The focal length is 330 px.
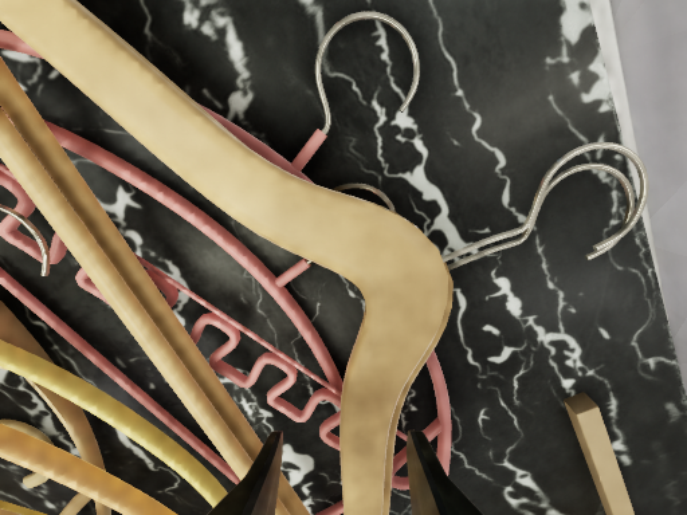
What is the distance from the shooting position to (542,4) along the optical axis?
148mm

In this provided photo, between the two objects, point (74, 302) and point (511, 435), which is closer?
point (74, 302)

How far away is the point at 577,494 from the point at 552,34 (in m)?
0.305

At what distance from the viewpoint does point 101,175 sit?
0.559 ft

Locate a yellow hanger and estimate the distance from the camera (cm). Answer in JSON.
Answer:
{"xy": [175, 452], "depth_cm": 19.2}

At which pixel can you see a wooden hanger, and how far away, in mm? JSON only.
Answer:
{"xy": [322, 236], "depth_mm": 136}

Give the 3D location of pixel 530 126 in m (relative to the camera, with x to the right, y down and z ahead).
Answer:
(0.093, -0.065, 0.164)

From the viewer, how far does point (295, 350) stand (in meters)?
0.204

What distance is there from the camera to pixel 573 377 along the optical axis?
21.2 cm

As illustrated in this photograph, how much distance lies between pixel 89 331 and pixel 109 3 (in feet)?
0.573

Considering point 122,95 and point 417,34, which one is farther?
point 417,34

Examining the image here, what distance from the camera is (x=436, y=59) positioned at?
155 millimetres

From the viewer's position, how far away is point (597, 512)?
0.824 ft

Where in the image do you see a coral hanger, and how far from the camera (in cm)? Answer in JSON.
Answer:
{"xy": [259, 267], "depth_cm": 17.7}

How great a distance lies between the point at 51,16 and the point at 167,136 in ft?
0.165

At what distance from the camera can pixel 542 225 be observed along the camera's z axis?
0.180 metres

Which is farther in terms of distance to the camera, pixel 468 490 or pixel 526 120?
pixel 468 490

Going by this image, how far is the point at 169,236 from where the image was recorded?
18.1 centimetres

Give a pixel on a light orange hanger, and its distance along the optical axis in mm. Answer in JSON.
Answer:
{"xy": [57, 466], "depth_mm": 163}

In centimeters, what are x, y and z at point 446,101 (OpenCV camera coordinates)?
(5.0, -7.6, 16.0)

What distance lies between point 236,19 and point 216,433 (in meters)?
0.202
